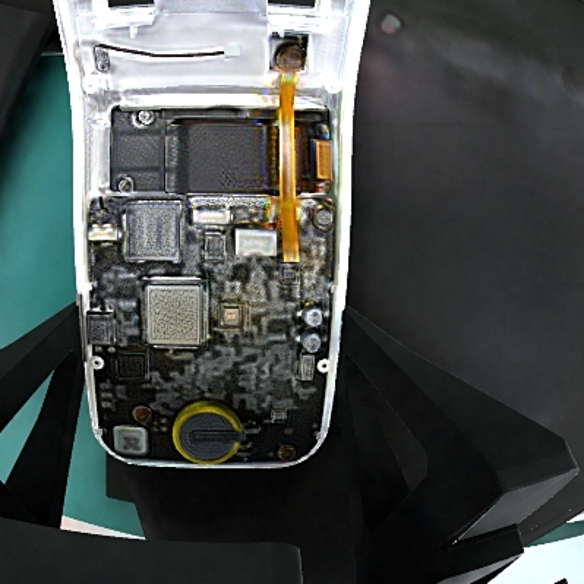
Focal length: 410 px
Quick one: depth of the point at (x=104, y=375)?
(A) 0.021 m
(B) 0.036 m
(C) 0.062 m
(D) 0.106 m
D

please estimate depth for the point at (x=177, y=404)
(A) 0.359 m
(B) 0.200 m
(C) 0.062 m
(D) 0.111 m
D

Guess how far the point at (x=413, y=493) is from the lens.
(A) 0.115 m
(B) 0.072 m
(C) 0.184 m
B

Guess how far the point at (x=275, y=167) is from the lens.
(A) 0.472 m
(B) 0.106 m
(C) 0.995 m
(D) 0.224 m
B

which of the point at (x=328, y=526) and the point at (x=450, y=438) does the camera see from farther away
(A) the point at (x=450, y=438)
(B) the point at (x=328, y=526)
B

